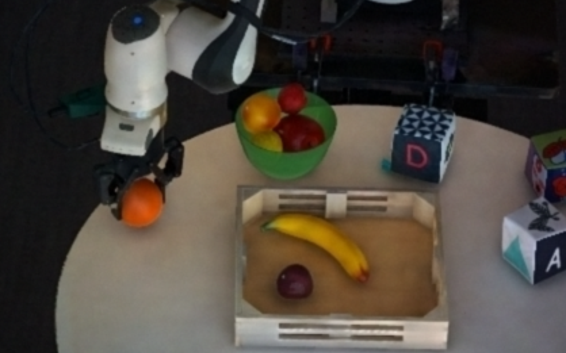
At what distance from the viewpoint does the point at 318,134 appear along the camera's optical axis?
4.056 meters

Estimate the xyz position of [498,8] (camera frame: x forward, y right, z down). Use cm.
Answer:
(443.5, 35.6, -27.6)

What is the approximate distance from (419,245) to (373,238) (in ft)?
0.225

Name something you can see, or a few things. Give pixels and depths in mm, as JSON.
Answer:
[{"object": "toy cube", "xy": [524, 233], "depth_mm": 3883}, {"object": "dark purple fruit", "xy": [297, 279], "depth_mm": 3840}, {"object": "yellow banana", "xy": [355, 264], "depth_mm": 3888}, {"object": "green bowl", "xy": [270, 161], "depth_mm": 4010}, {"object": "patterned toy block", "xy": [417, 127], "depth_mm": 4043}]

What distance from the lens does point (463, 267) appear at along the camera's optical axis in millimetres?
3941

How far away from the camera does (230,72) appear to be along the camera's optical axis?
3.775m

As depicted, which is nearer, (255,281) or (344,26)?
(255,281)

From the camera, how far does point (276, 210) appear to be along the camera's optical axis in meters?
4.000

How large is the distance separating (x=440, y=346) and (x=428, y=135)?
1.225 feet

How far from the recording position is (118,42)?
3.735 m

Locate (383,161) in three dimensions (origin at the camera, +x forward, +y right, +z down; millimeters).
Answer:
(4091, 153, -23)

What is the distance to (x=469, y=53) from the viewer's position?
4.344 metres

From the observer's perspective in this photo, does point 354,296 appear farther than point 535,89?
No

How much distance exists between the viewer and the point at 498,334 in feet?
12.593

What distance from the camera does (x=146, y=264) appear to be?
3925 millimetres

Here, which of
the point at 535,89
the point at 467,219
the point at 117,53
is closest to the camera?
the point at 117,53

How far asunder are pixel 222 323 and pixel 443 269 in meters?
0.325

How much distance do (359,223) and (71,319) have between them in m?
0.465
